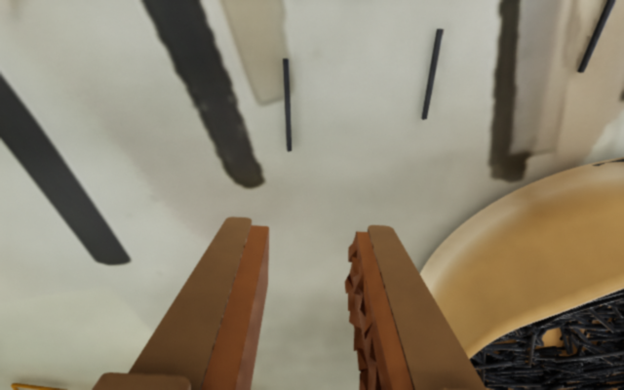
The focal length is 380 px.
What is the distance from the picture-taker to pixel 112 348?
0.617 feet

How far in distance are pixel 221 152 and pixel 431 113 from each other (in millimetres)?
64

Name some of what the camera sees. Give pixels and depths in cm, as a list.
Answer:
- thin black rod (601, 21): 9.3 cm

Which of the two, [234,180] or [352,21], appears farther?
[234,180]

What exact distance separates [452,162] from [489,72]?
2.9cm

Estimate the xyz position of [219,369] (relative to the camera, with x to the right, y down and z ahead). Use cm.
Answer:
(-0.9, 1.7, 3.6)

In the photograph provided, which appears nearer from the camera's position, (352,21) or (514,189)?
(352,21)

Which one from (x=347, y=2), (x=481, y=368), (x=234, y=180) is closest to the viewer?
(x=347, y=2)

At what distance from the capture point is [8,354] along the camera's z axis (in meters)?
0.192

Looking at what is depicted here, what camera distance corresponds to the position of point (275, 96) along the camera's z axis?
107mm

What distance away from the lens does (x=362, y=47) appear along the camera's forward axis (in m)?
0.099

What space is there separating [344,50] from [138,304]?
0.450 feet

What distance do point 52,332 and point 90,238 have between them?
74 millimetres

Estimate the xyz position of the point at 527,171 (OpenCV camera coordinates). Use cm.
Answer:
(6.9, -0.8, 12.2)

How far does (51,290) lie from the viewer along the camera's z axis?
0.528ft

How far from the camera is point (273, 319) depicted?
0.563 feet

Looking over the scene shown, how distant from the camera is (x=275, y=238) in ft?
0.463

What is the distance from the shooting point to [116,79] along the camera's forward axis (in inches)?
4.13
